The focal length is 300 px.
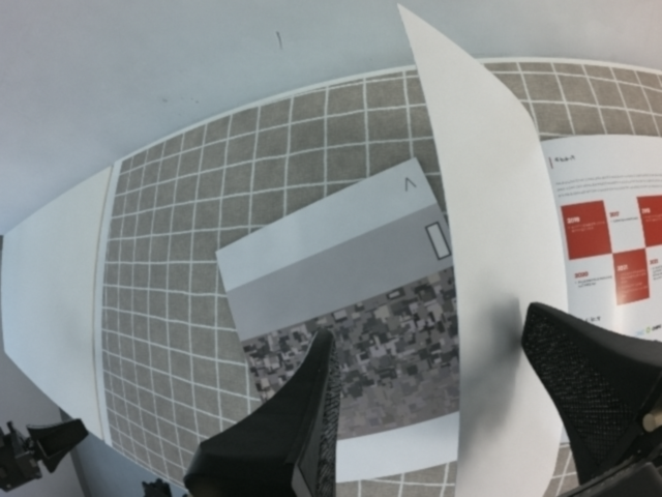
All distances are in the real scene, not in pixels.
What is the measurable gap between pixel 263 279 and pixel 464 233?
25.2 centimetres

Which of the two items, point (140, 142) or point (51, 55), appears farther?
point (140, 142)

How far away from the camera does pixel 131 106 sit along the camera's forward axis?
1.018 feet

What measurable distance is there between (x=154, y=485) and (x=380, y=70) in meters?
0.734

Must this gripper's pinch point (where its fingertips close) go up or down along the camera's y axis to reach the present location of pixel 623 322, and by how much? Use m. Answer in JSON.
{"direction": "down", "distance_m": 0.033}

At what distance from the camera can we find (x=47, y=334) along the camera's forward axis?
1.727 feet

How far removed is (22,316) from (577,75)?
144.9 cm

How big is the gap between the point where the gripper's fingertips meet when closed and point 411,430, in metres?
0.198

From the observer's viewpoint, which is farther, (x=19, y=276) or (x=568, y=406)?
(x=19, y=276)

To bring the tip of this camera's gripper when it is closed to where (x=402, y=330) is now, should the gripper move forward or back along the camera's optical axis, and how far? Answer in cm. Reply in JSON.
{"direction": "forward", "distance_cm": 15.2}

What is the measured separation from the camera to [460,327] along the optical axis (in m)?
0.082

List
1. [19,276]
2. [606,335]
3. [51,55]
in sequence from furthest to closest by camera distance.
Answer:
1. [19,276]
2. [51,55]
3. [606,335]

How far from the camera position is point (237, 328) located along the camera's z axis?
31.7cm

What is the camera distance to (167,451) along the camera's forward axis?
346 mm

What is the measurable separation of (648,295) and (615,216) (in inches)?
3.27

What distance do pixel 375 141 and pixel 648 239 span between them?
296 mm

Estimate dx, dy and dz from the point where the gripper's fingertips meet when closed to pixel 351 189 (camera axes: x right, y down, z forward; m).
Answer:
(-0.020, -0.091, 0.183)

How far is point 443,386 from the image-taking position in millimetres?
242

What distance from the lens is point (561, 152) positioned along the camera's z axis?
21.8cm

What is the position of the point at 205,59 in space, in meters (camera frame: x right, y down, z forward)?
(-0.133, -0.199, 0.259)

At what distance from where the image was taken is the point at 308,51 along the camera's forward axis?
0.267 m

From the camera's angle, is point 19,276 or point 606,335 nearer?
point 606,335

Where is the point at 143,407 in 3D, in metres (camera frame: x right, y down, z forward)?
(-0.294, 0.248, 0.367)

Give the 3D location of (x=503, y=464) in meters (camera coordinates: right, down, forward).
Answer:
(0.075, 0.094, 0.094)

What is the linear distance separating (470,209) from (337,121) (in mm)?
248

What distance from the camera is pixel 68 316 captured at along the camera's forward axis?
475mm

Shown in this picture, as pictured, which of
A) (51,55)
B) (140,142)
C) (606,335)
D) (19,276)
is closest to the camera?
(606,335)
